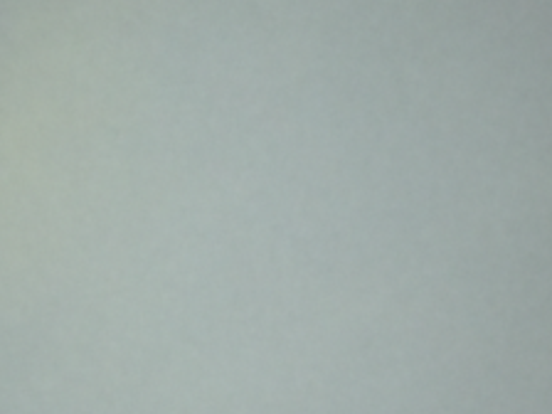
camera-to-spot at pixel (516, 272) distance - 18 centimetres
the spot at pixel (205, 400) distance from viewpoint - 15 centimetres
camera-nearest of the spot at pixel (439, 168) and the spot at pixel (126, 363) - the spot at pixel (126, 363)
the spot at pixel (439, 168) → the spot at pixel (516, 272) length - 2 centimetres
